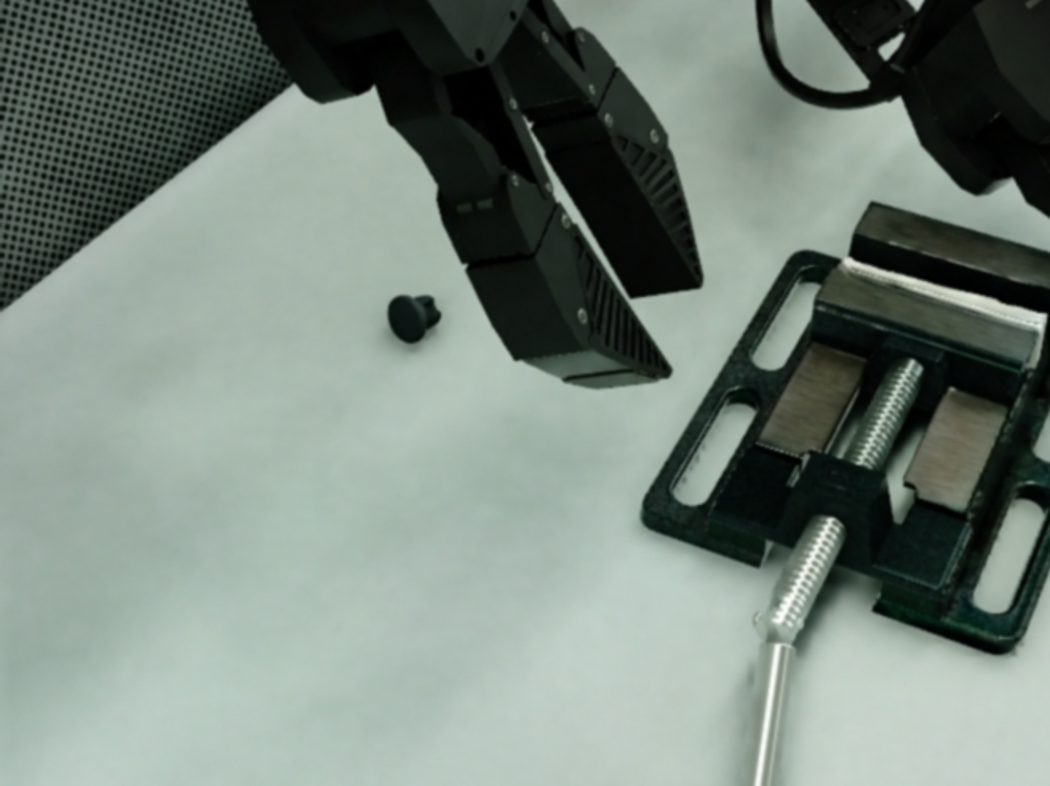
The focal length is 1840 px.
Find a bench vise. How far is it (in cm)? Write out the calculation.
Position in the image: (897, 320)
Opposite edges: (703, 400), (1038, 601)
Size in the image = sqrt((1038 - 703)^2 + (601 - 400)^2) = 391 px
True size: about 13.9 cm
Distance = focal length * true size / size in the image = 1840 * 13.9 / 391 = 65.4 cm
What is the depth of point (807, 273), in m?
0.72
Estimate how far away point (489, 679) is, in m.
0.59
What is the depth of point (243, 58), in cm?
82.5
